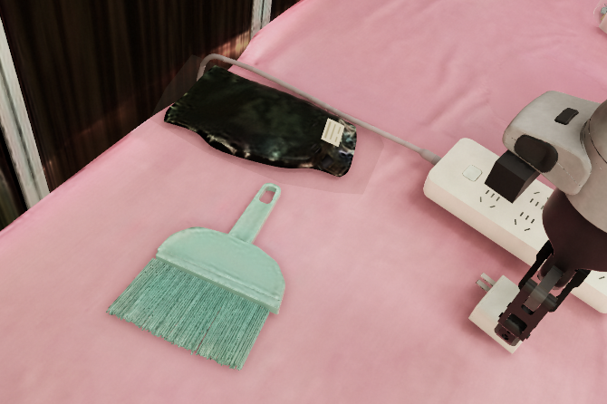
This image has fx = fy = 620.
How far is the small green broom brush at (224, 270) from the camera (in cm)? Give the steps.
True size ≈ 12.4 cm
Endpoints: (171, 235), (279, 306)
Apparent size = √((279 - 171)² + (306 - 235)²) = 129 px
Depth = focal length × true size / apparent size = 620 × 12.4 / 129 = 59.6 cm
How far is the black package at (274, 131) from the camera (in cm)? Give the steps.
True size ≈ 25.8 cm
Endpoints: (166, 87), (372, 172)
Apparent size = √((372 - 166)² + (172 - 87)²) = 223 px
Depth = focal length × true size / apparent size = 620 × 25.8 / 223 = 71.7 cm
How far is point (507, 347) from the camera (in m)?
0.565
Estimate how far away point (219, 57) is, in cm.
76.5
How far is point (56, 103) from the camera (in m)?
1.133
